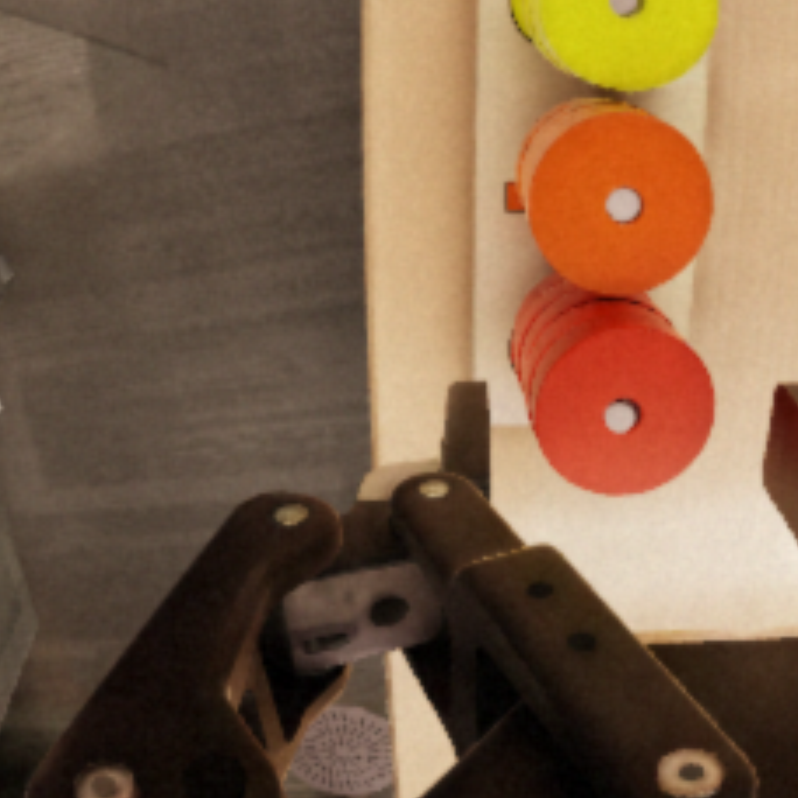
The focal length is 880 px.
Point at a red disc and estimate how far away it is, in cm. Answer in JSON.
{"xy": [565, 369], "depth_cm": 17.0}
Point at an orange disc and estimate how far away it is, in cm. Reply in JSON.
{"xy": [565, 236], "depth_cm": 16.9}
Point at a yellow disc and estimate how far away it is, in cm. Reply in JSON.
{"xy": [680, 12], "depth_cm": 16.1}
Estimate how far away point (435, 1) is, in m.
0.197
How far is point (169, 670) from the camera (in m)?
0.080
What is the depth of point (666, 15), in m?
0.161
